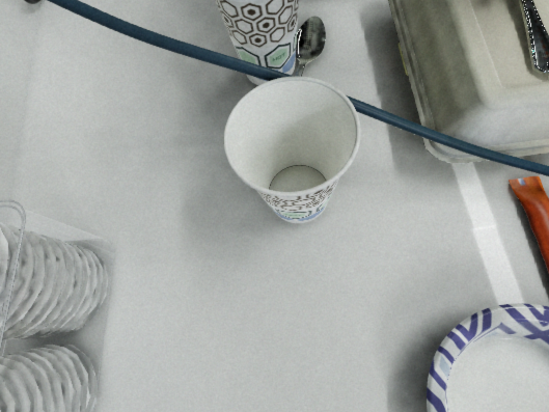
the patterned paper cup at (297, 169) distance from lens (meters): 0.294
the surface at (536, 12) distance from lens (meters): 0.230
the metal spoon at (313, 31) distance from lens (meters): 0.348
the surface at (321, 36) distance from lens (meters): 0.344
